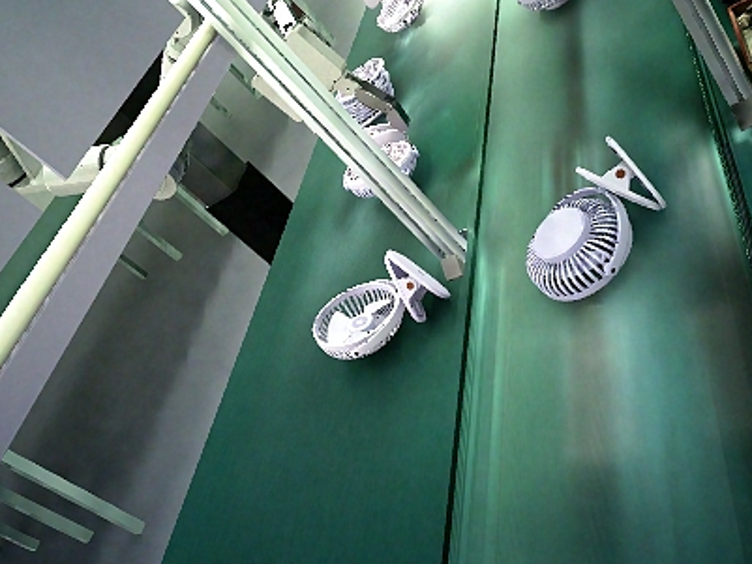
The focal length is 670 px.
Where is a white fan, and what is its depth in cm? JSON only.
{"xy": [576, 229], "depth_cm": 81.5}
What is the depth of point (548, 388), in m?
0.778
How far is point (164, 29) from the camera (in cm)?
72.6
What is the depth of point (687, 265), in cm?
76.0
